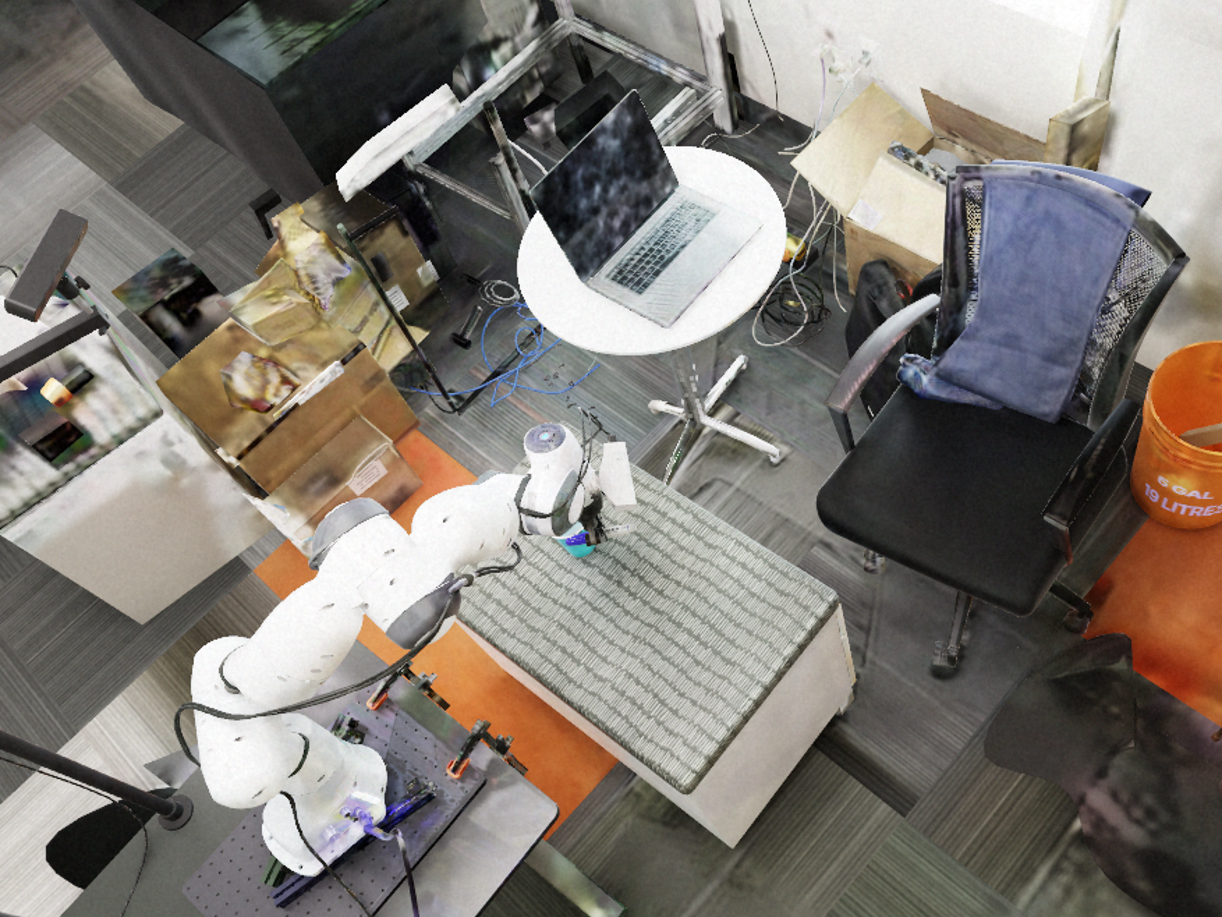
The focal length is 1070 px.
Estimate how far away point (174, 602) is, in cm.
304.0
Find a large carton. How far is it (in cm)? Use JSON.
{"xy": [305, 395], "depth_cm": 279.1}
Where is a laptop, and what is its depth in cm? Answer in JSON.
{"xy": [669, 258], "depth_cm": 231.6}
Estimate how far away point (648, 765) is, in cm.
198.4
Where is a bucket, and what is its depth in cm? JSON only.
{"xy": [1217, 455], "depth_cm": 230.4}
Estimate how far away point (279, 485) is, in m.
2.906
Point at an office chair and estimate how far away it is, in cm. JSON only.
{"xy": [930, 496], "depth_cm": 220.2}
